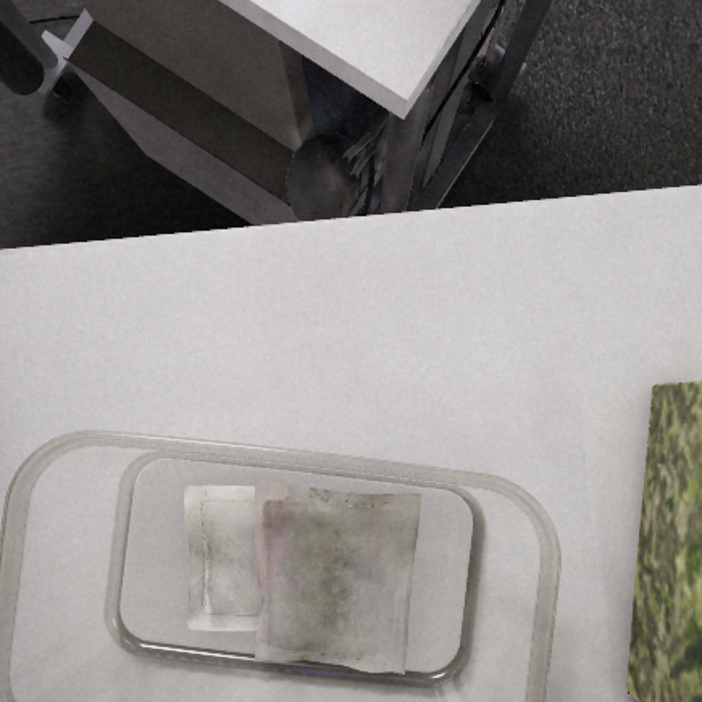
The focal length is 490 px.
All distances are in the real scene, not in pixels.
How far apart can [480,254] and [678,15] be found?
1403 mm

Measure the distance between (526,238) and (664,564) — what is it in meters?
0.145

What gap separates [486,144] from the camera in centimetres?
116.9

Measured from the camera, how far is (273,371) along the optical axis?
0.212 metres

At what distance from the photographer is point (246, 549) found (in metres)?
0.188

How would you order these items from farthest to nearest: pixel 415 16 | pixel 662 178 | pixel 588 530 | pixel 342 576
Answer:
1. pixel 662 178
2. pixel 415 16
3. pixel 588 530
4. pixel 342 576

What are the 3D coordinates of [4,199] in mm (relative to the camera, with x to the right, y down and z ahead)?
(-789, -335, 1185)

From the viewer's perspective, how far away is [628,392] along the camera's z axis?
20.7cm

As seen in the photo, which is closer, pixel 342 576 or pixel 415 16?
pixel 342 576

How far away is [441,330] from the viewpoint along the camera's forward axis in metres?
0.213

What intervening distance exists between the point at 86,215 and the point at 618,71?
126.6cm

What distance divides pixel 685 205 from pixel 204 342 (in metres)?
0.218

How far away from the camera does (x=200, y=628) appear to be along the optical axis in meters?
0.190

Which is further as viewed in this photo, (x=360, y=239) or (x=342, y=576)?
(x=360, y=239)

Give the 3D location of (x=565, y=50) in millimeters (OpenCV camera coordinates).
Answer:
(498, -680, 1190)

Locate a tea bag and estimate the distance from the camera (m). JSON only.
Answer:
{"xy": [367, 559], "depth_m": 0.177}

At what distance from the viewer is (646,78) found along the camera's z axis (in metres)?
1.177

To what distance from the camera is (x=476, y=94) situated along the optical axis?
1.172 metres
